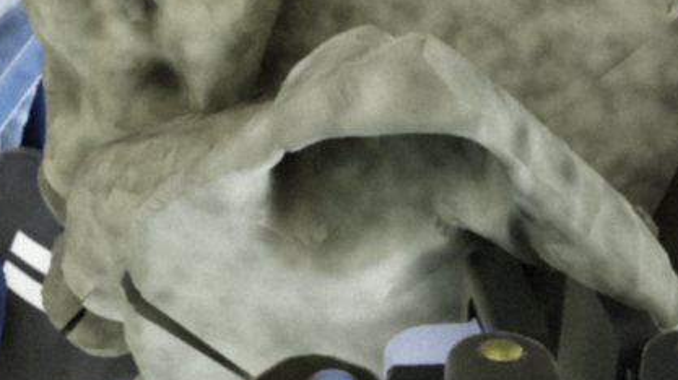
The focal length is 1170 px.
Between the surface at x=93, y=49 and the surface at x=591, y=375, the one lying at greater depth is the surface at x=93, y=49.
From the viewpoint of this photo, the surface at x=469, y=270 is 15.6 centimeters away.
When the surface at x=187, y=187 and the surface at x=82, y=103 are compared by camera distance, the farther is the surface at x=82, y=103.
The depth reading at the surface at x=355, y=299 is 16.0 centimeters.
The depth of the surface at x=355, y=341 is 16.5 centimeters.
